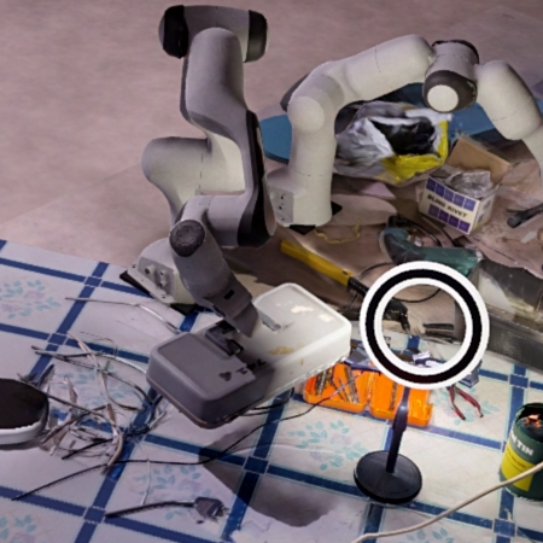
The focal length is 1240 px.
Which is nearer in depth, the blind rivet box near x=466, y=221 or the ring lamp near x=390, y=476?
ring lamp
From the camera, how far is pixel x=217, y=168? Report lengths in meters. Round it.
2.6
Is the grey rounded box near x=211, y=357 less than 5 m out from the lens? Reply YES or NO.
YES
